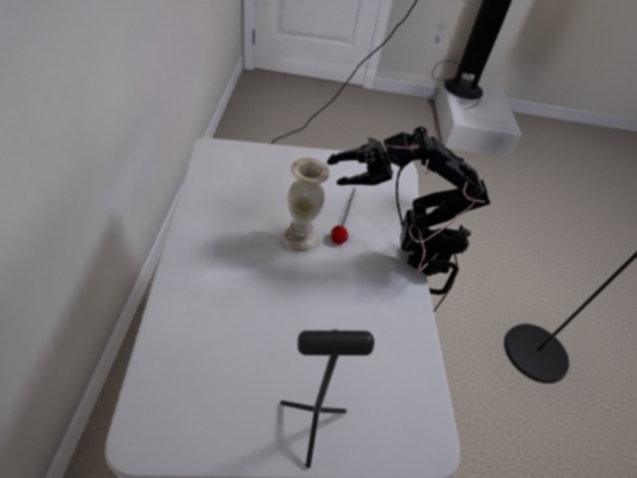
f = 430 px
Between the red rose at 341,232 and the marble vase at 312,189, which is nearer the lens?
[A] the marble vase
[B] the red rose
[A] the marble vase
Could you check if pixel 544,360 is closer to the camera than 100cm?
[A] Yes
[B] No
[B] No
Out of pixel 582,357 and pixel 308,167, which is closer in?
[A] pixel 308,167
[B] pixel 582,357
[A] pixel 308,167
How far from the camera would you say pixel 150,372 is?
[A] 71.6cm
[B] 7.1cm
[C] 33.2cm
[D] 15.4cm
[A] 71.6cm
